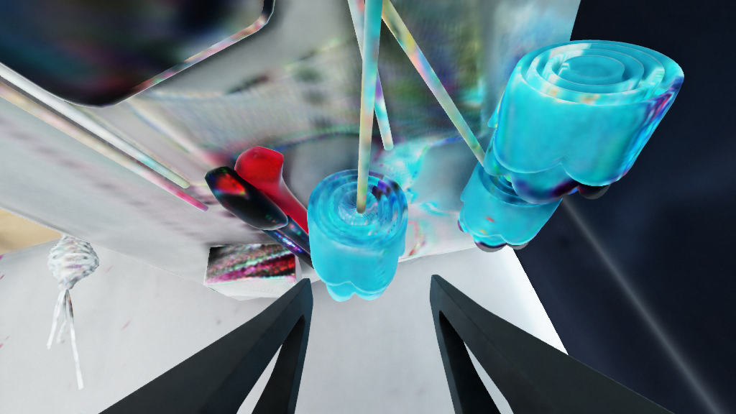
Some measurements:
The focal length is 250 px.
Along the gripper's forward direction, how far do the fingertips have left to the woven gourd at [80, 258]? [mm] Looks like 145mm.
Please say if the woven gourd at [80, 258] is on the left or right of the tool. Left for the woven gourd at [80, 258].
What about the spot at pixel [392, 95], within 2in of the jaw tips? no
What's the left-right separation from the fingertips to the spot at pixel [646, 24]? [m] 0.129m to the right or so.
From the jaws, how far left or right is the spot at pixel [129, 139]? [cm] Something like 9.4cm to the left.
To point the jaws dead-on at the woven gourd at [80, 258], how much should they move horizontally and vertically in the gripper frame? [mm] Shift 319mm to the left and 89mm down.
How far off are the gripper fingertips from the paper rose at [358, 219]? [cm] My estimate: 3.1cm.
